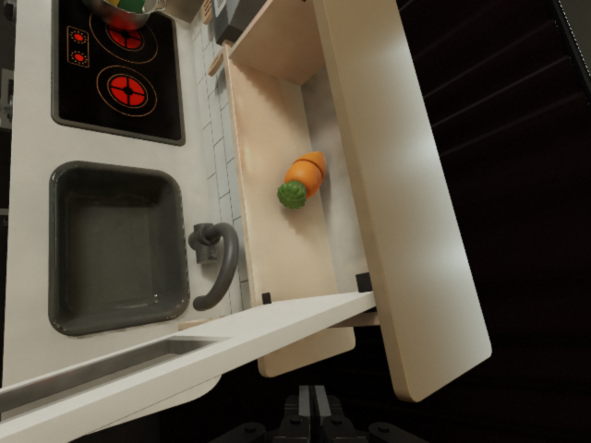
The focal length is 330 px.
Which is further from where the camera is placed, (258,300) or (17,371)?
(17,371)

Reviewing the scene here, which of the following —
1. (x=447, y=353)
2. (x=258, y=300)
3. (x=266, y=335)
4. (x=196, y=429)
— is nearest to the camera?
(x=266, y=335)

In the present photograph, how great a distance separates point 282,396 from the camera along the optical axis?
119.4 cm

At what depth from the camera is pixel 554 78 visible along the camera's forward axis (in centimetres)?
81.4

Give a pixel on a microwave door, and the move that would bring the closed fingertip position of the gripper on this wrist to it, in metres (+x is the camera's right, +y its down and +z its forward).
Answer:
[66,408], offset (-0.082, -0.039, -0.067)

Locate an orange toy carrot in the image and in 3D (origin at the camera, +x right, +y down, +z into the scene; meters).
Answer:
[319,161], at (0.026, -0.064, 0.349)

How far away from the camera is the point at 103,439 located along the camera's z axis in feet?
2.777

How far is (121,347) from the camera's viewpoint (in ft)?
1.468

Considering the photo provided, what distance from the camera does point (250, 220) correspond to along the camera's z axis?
315 millimetres

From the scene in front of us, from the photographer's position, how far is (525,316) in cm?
85.9

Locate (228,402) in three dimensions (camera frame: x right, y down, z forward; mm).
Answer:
(-216, 584, 1066)

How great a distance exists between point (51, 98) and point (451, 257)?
21.98 inches

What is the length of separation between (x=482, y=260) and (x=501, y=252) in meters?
0.053

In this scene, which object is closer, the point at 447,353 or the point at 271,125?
the point at 447,353

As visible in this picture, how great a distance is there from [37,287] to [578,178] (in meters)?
1.065

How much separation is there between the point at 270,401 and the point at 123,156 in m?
0.990

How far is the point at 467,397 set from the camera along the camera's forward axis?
963 millimetres

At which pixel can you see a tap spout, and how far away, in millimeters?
(224, 276), 425 millimeters

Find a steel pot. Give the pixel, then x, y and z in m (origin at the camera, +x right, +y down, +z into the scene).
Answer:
(123,18), at (-0.284, -0.334, 0.546)

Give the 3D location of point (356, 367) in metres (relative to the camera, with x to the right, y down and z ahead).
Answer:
(0.227, 0.542, 1.226)

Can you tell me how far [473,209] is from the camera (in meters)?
0.950
